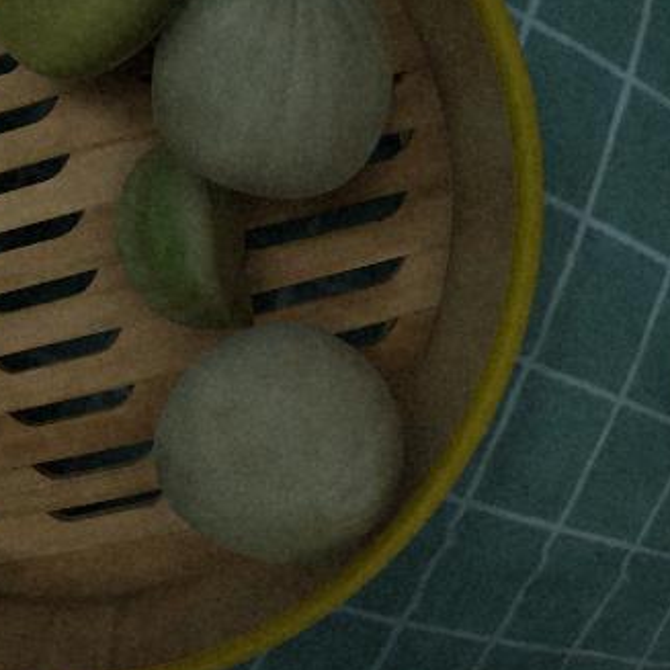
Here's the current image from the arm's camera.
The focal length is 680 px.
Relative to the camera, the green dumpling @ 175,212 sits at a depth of 131 mm.
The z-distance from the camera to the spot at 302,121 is 109 mm.
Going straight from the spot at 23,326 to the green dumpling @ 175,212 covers 49 mm.
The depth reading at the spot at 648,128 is 193 mm.
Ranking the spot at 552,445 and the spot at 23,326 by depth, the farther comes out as the spot at 552,445.
